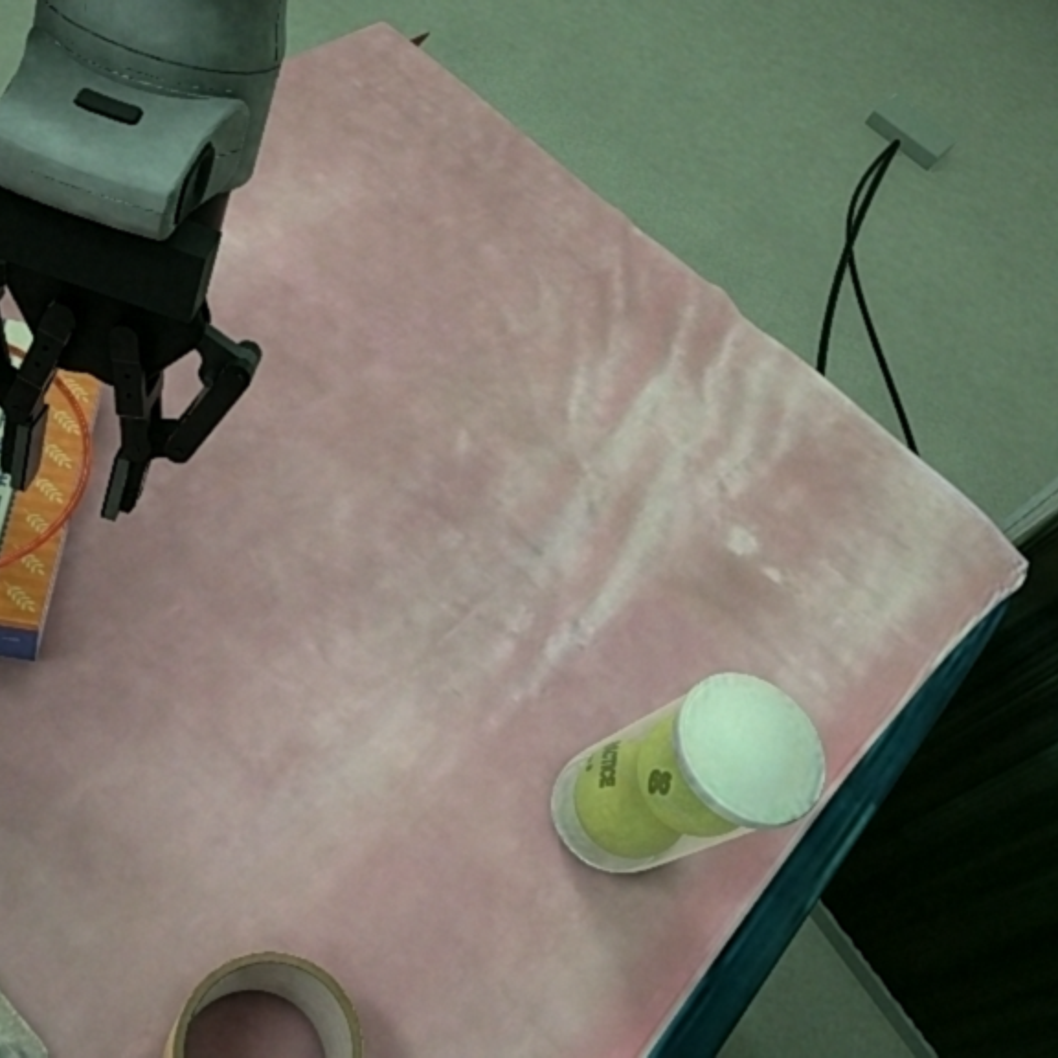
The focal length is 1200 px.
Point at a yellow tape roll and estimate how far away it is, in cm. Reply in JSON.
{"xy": [239, 974], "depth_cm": 55.6}
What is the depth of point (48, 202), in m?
0.384
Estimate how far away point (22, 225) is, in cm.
39.8
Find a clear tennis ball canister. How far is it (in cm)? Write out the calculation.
Pixel: (640, 810)
Endpoints: (607, 738), (671, 861)
Span in pixels = √((671 - 607)² + (861 - 738)²) = 139 px
Actual span ≈ 7.1 cm
Depth = focal length · actual span / span in pixels = 1200 · 7.1 / 139 = 61.3 cm
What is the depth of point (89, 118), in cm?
38.7
